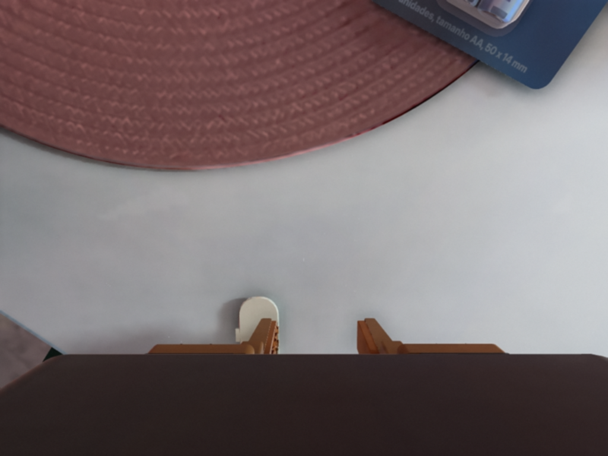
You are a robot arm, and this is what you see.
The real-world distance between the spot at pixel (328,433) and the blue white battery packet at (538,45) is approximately 6.8 in.
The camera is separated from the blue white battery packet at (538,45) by 6.5 in.
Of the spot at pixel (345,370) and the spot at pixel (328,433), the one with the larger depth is the spot at pixel (345,370).
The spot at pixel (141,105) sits 6.9 in from the camera.
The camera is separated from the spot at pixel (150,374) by 3.3 in.
